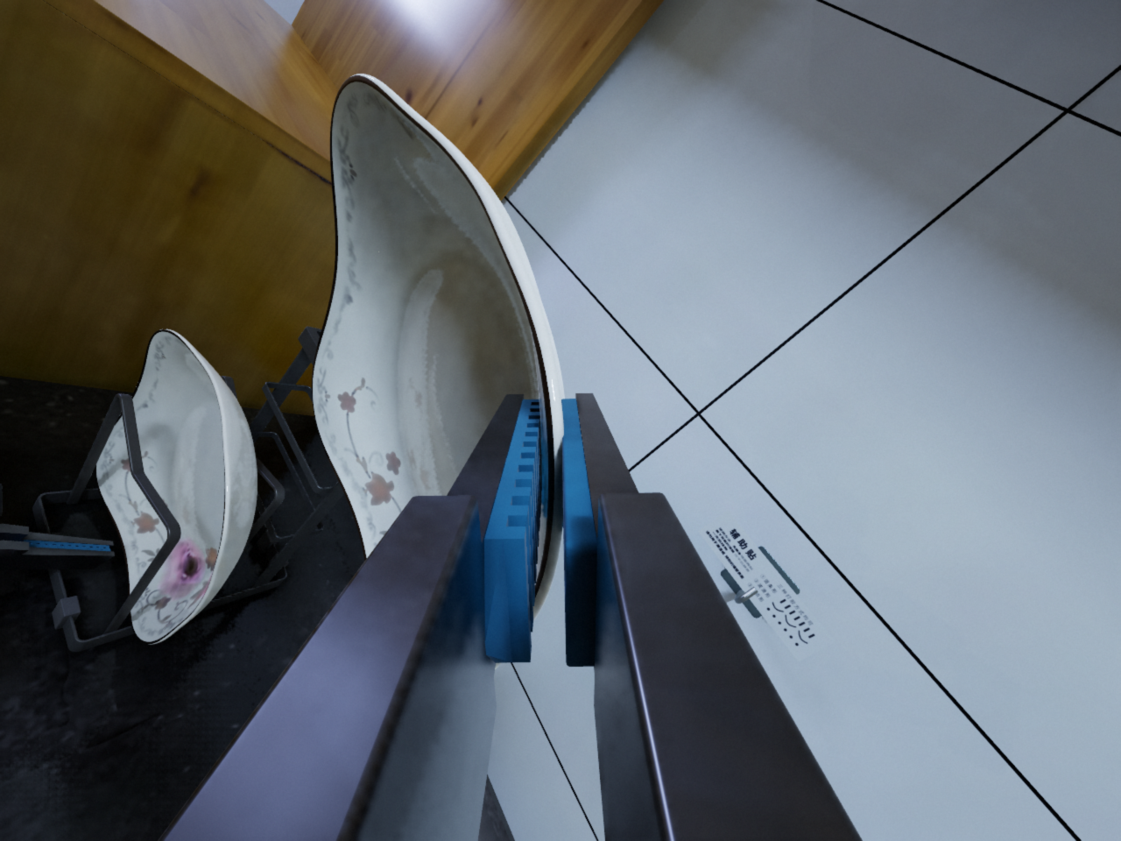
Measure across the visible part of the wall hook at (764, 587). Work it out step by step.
True span: about 4.1 cm
Edge pixels: (744, 605), (784, 571)
Apparent span = sqrt((784 - 744)^2 + (605 - 571)^2) = 52 px
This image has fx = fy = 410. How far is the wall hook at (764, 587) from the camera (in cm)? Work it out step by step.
Depth = focal length * true span / apparent span = 410 * 4.1 / 52 = 32.3 cm
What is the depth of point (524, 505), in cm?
4.5
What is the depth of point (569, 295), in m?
0.435
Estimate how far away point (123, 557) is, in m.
0.326
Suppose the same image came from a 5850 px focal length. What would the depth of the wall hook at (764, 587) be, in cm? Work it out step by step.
Depth = focal length * true span / apparent span = 5850 * 4.1 / 52 = 461.2 cm
